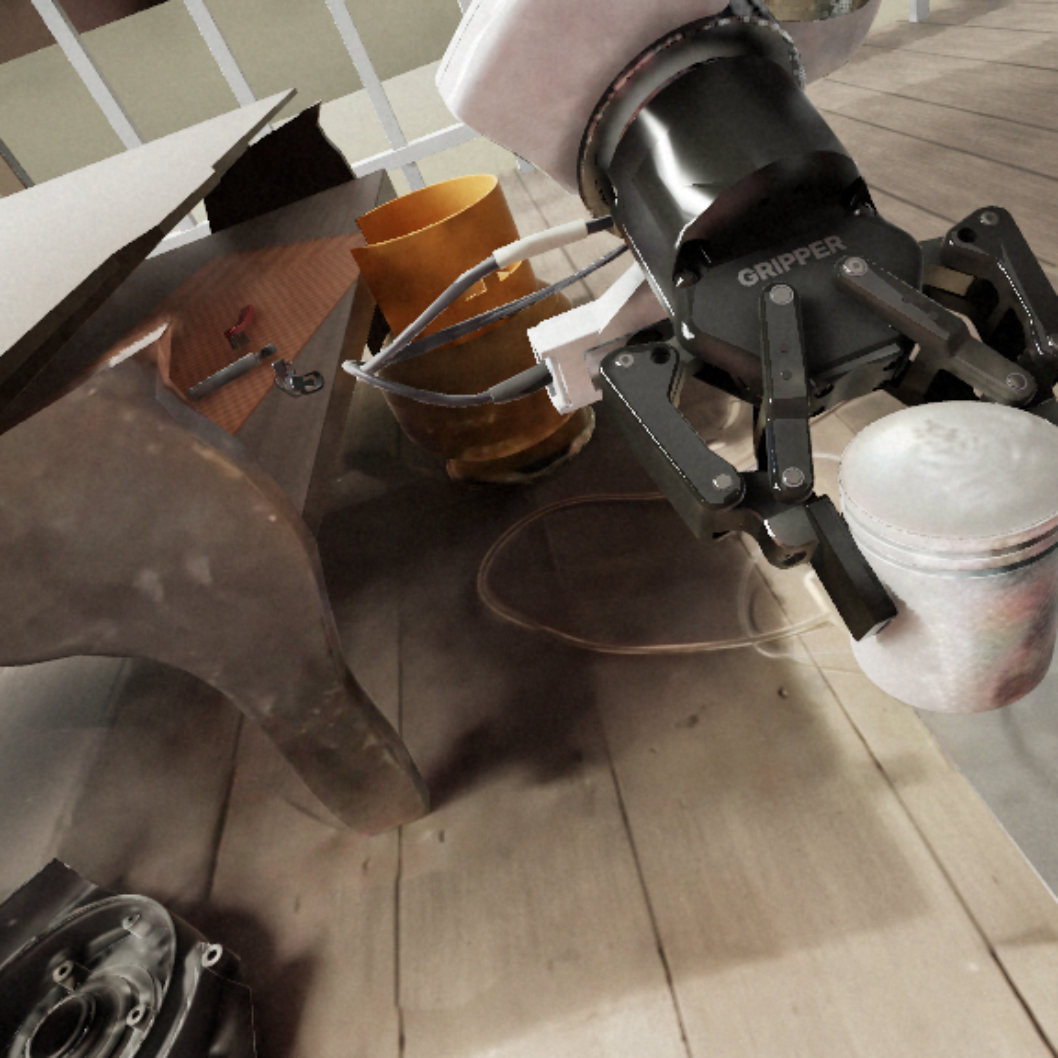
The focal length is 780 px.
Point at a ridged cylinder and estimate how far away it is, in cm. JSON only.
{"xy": [996, 472], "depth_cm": 19.1}
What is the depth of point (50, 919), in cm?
63.3
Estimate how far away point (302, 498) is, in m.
0.527
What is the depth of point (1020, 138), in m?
1.358
